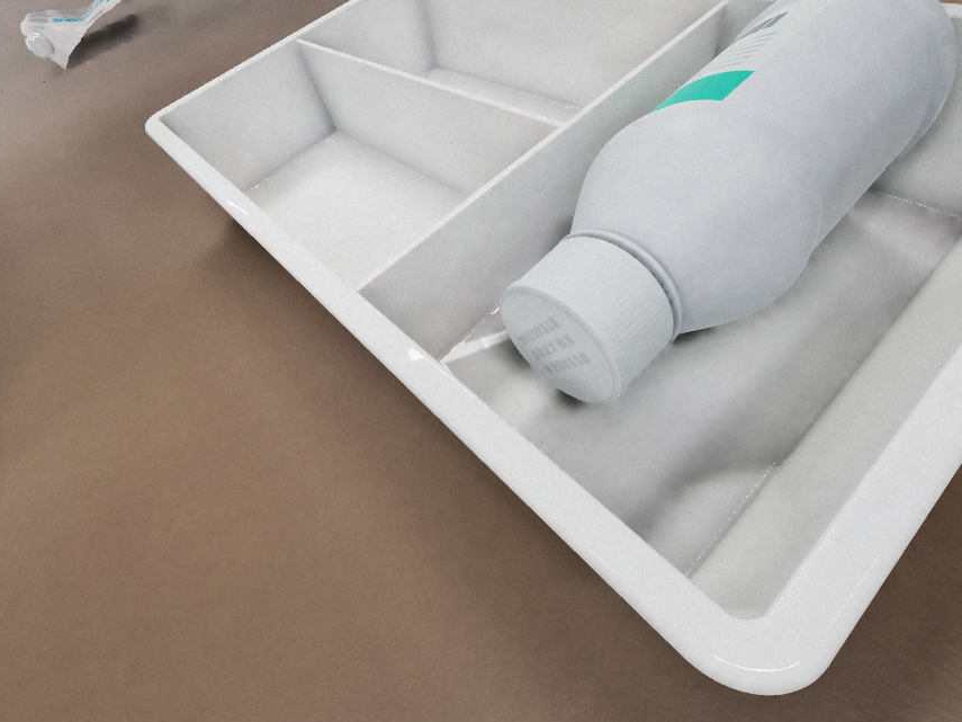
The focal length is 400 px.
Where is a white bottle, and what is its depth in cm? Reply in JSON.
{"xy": [744, 237], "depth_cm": 6.7}
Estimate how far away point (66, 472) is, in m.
0.126
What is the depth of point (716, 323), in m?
0.083
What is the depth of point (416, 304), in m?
0.096
